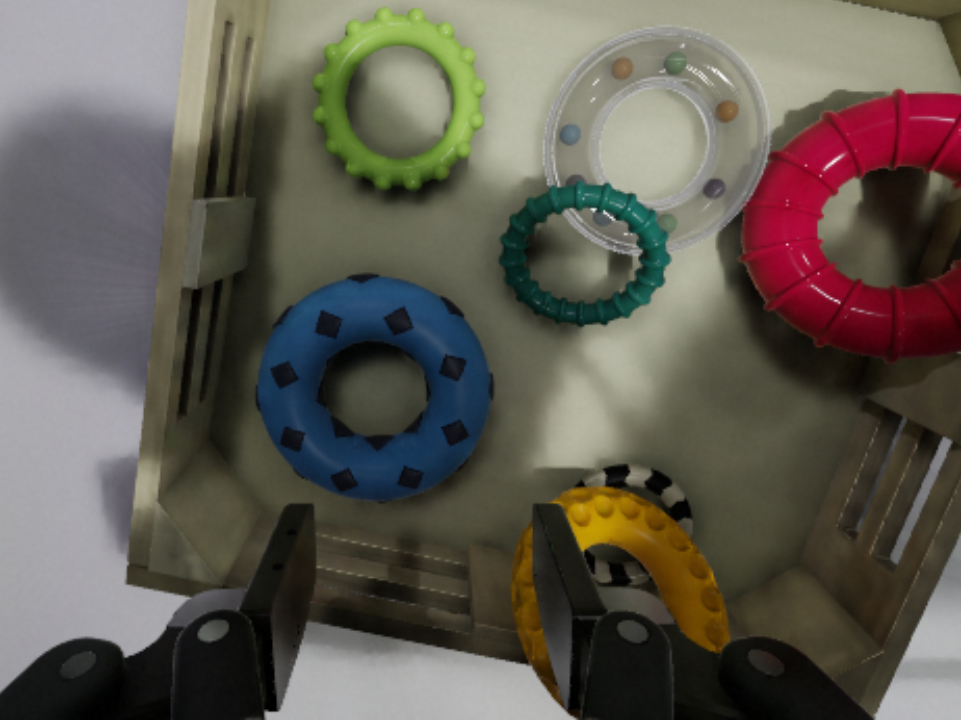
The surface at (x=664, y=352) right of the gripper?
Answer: yep
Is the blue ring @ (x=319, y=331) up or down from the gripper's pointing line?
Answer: up
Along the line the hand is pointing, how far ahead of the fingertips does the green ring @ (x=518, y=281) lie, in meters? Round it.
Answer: 0.09 m
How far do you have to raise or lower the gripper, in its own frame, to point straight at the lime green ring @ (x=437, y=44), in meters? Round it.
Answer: up: 0.14 m
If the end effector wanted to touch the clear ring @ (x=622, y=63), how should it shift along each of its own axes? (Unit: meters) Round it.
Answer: right: 0.07 m, up: 0.13 m, forward: 0.08 m
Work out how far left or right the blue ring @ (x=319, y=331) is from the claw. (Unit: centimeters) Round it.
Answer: left: 4 cm
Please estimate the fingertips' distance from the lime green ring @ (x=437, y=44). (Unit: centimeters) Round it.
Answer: 17 cm
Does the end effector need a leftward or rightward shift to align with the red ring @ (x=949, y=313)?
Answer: right
